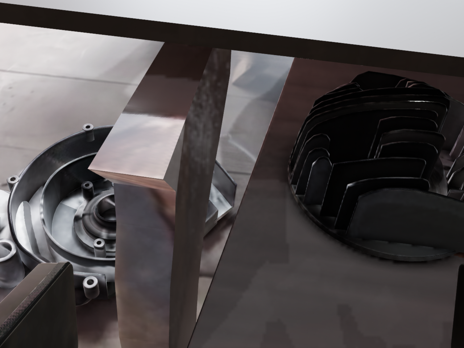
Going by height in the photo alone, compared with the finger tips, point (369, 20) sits higher.
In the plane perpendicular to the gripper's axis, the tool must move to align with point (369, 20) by 5 cm right and 7 cm up.
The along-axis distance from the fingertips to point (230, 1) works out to 9 cm.
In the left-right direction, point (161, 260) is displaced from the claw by 4 cm left.
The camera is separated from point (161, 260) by 21 cm.
